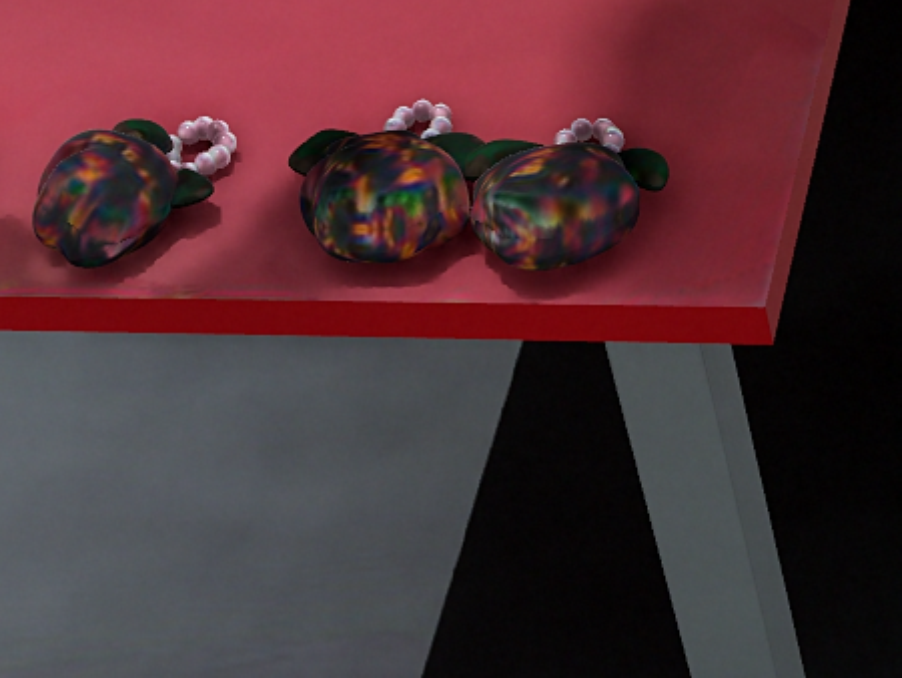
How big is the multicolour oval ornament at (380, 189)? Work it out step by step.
True size ~ 6.1 cm
Endpoints: (300, 214), (464, 164)
Size in the image = sqrt((464 - 300)**2 + (214 - 164)**2) = 171 px
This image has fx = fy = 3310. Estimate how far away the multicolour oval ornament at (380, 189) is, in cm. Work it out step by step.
Distance = focal length * true size / size in the image = 3310 * 6.1 / 171 = 118.1 cm
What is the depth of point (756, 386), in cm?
169.4
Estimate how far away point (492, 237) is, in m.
1.150
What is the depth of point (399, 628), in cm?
202.3
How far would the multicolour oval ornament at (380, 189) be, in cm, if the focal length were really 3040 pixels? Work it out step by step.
Distance = focal length * true size / size in the image = 3040 * 6.1 / 171 = 108.4 cm
